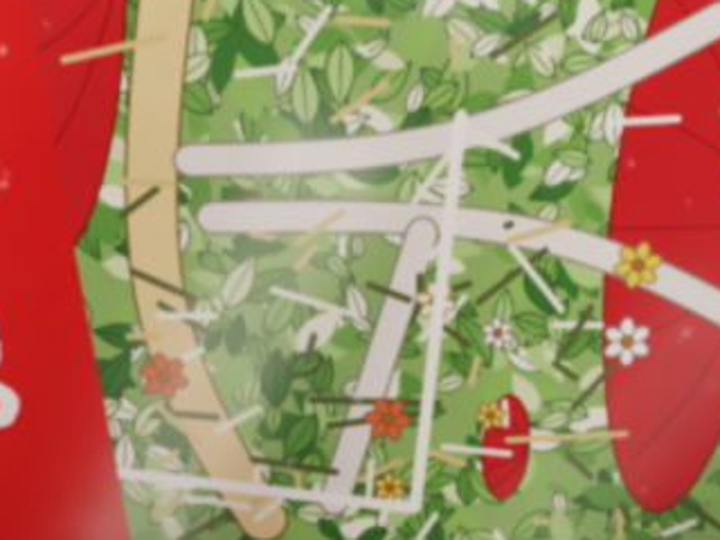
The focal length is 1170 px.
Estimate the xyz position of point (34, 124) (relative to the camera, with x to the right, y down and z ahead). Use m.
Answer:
(-0.033, -0.015, 0.120)

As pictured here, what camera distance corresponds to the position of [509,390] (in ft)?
0.412

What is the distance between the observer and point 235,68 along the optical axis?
11.9cm

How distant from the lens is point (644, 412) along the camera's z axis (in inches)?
4.97

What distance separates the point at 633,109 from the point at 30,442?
7.3 centimetres

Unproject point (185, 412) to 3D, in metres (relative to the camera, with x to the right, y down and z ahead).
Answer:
(-0.019, 0.016, 0.126)

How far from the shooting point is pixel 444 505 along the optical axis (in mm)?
128

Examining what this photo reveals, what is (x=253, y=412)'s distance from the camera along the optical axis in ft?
0.414

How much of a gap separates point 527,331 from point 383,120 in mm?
27

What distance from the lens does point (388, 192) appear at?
0.121 m

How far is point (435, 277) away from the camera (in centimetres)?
12.3

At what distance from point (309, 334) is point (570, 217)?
30 millimetres

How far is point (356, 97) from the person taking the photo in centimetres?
11.9

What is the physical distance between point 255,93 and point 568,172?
0.033 metres

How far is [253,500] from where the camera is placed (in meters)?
0.128

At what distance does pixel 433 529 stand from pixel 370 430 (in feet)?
0.045

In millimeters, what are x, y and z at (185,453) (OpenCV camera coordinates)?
(-19, 20, 127)
